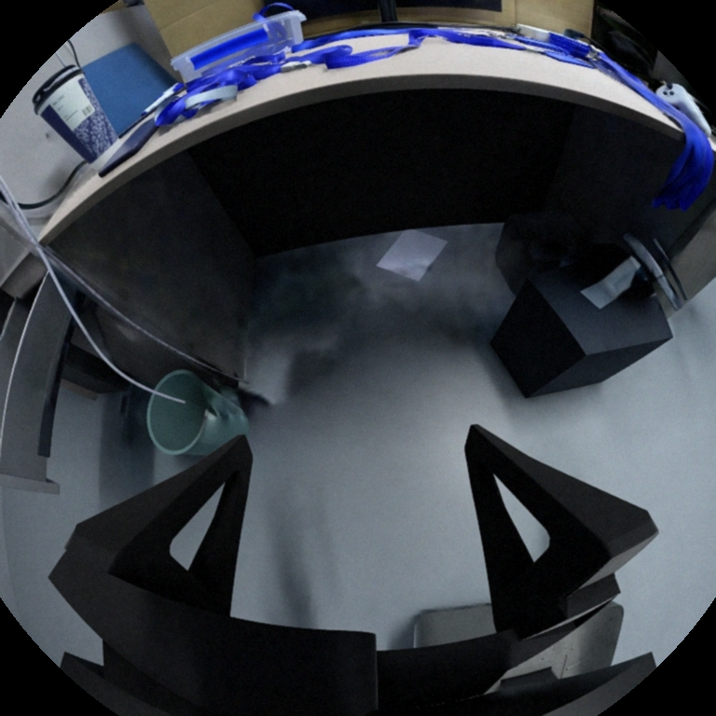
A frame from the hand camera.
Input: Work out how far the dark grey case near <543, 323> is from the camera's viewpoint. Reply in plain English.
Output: From where the picture was taken, the dark grey case near <543, 323> is about 54.3 centimetres away.
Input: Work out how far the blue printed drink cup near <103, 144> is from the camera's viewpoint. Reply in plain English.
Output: From where the picture was taken, the blue printed drink cup near <103, 144> is about 23.6 centimetres away.
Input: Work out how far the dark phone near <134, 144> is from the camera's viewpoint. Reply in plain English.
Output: From where the picture was taken, the dark phone near <134, 144> is about 22.2 centimetres away.
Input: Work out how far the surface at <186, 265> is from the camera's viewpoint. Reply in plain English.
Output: From where the picture was taken, the surface at <186, 265> is about 66.0 centimetres away.
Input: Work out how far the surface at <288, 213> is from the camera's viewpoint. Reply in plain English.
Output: From where the picture was taken, the surface at <288, 213> is about 92.9 centimetres away.
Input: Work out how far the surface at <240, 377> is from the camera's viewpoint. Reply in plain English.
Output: From where the picture was taken, the surface at <240, 377> is about 90.5 centimetres away.
